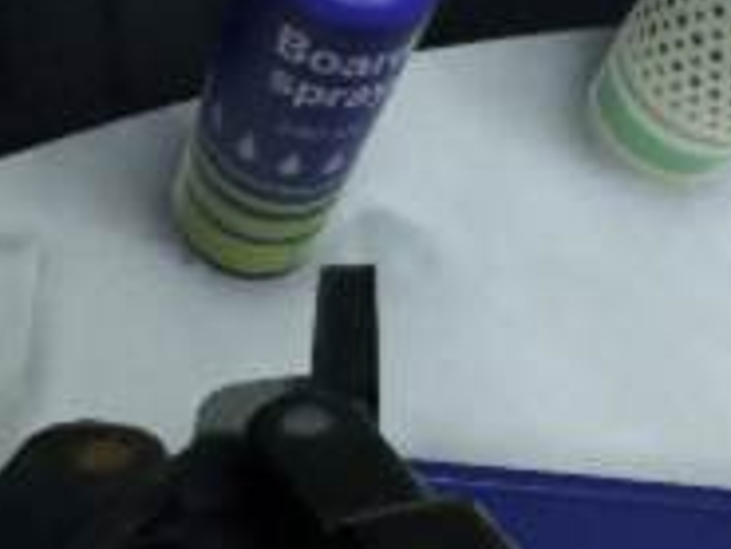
**Question:** Is point (215, 345) or is the blue spray bottle near (306, 9) the farther one from the camera?
**Answer:** point (215, 345)

**Question:** So is point (120, 274) further from the camera than 100 cm, would you say?
**Answer:** no

**Question:** How far does the camera sit from point (112, 41)?
**Answer:** 137.2 cm

**Question:** Where along the depth axis is point (464, 231), counting from the camera?
**Answer:** 47.0 cm

**Question:** How far back from the lens is point (88, 254)?
**Answer:** 42.2 cm

**Question:** Depth estimate for point (278, 175), please.
**Answer:** 38.0 cm

**Question:** Find the depth of point (73, 452).
**Answer:** 11.8 cm

**Question:** Report the point-to-point distance between the blue spray bottle near (306, 9) and point (88, 254).
**Answer:** 13.7 cm

